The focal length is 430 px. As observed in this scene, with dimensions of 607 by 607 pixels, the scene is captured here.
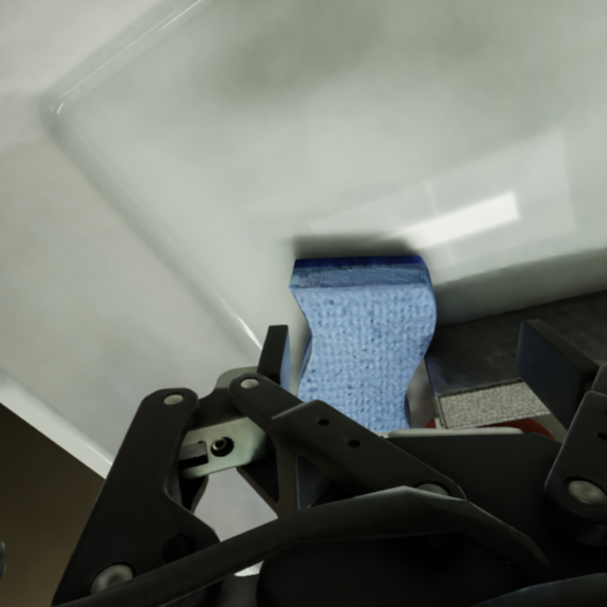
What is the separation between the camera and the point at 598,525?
0.067m

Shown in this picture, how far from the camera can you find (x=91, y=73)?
0.173 metres

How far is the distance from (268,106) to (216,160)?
0.034 m

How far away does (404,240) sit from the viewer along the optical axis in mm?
208

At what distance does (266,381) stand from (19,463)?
0.342 meters

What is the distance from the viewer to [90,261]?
18.3 cm

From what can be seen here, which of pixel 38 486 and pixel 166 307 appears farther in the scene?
pixel 38 486

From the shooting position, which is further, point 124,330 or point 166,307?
point 166,307

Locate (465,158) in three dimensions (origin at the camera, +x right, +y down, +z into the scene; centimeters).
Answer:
(7.1, -6.3, 18.1)

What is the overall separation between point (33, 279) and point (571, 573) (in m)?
0.174

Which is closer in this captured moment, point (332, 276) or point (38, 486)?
point (332, 276)

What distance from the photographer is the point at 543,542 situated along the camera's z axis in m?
0.071

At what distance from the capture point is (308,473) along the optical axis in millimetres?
98

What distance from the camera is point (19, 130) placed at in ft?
0.563

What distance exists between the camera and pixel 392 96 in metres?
0.169

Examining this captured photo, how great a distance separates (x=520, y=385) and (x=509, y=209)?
0.264 ft

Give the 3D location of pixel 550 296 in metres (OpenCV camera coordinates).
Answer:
(0.129, -0.004, 0.219)
